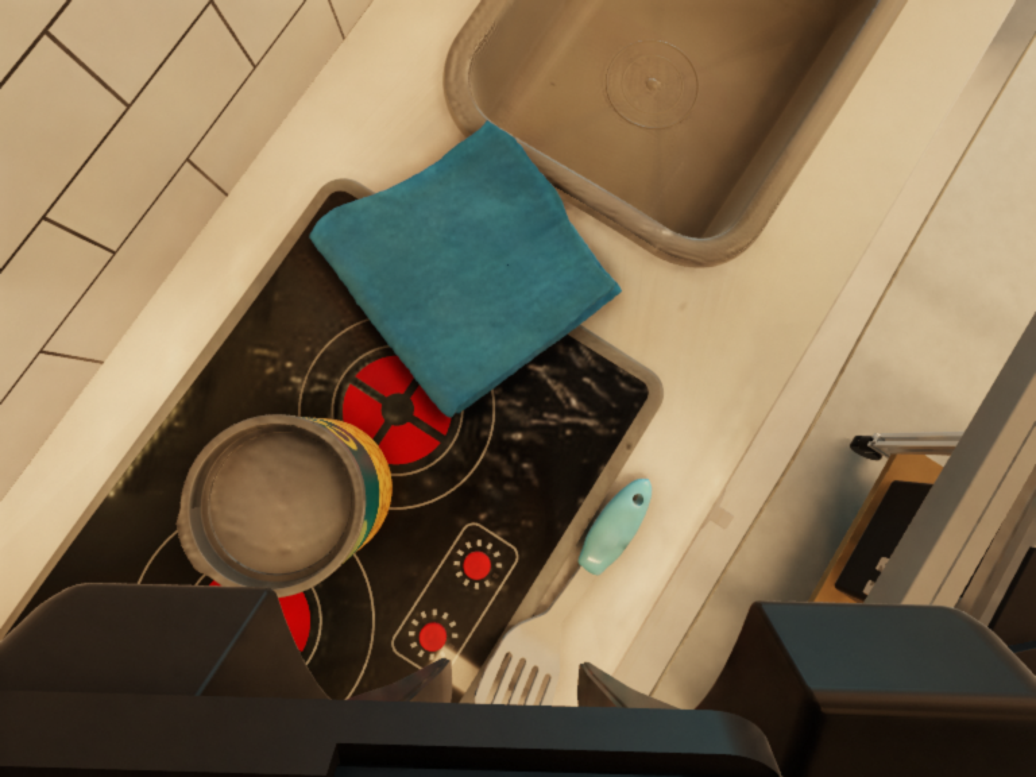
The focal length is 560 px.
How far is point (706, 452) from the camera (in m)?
0.269
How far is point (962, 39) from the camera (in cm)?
29.4
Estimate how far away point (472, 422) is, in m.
0.262
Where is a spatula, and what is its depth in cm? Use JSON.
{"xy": [540, 646], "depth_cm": 25.2}
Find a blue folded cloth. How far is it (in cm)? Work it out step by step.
Position in the image: (429, 273)
Opposite edges: (375, 326), (557, 192)
Span in the image = sqrt((557 - 375)**2 + (326 - 192)**2) = 226 px
Real span ~ 10.7 cm
Depth = focal length * real span / span in the image = 560 * 10.7 / 226 = 26.5 cm
